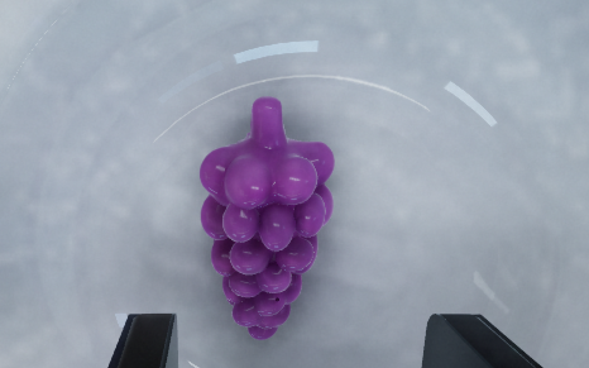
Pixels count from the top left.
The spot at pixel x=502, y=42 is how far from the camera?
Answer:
0.144 meters
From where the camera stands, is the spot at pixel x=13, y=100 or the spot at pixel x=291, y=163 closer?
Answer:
the spot at pixel x=13, y=100
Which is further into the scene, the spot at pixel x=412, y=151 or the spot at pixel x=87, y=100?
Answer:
the spot at pixel x=412, y=151
